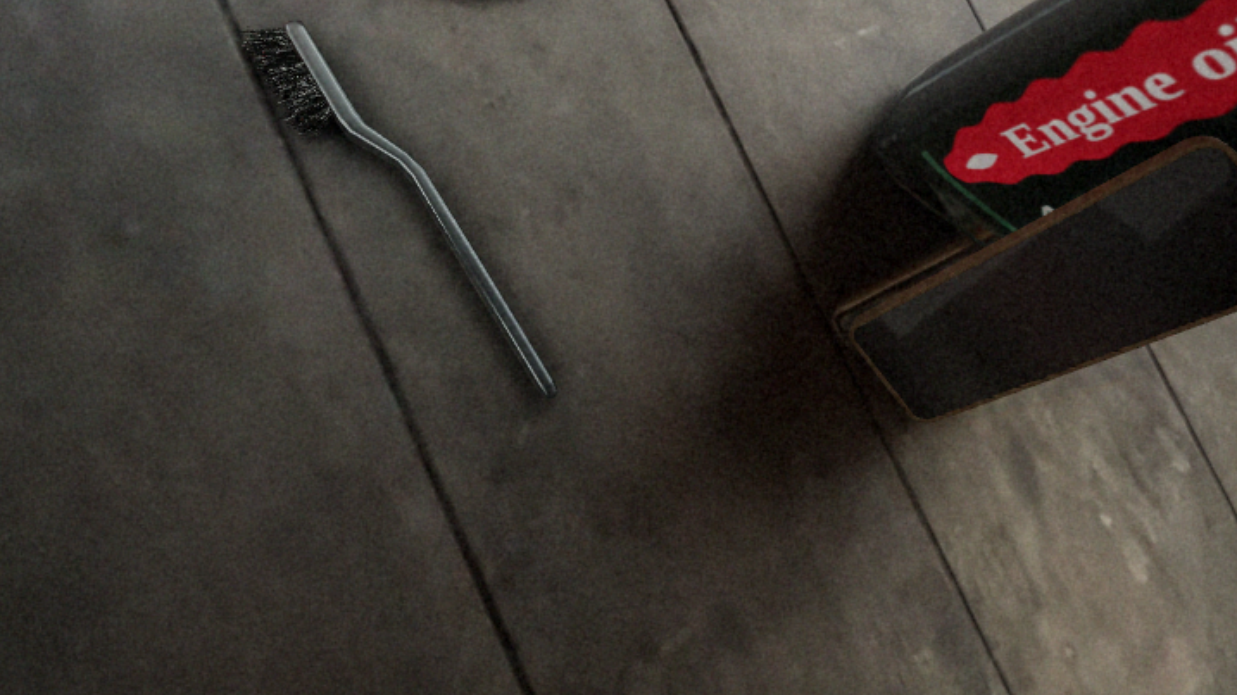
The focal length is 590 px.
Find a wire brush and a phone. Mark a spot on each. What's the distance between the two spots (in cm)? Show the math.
Wire brush: pixel (328, 88), depth ~ 22.9 cm
Phone: pixel (1146, 266), depth ~ 21.6 cm
Difference in the image plane ~ 31.1 cm
Depth difference = 22.9 - 21.6 = 1.3 cm
Total distance = sqrt(difference in the image plane**2 + depth difference**2) = sqrt(31.1**2 + 1.3**2) = 31.1 cm
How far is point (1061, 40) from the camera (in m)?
0.217
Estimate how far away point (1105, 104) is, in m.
0.213
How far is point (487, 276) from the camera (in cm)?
23.1
